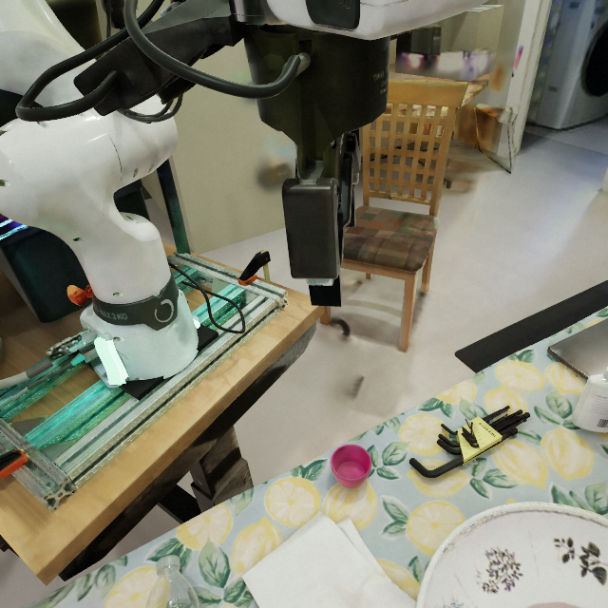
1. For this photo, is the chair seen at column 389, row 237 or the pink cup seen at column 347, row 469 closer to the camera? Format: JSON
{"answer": "pink cup"}
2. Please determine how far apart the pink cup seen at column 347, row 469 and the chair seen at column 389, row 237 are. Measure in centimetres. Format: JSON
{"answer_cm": 128.6}
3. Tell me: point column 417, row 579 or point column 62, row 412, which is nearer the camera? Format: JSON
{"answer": "point column 417, row 579"}
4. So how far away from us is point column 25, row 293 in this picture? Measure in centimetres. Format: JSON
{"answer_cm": 87.3}
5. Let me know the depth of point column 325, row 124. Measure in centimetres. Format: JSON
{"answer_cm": 24.3}
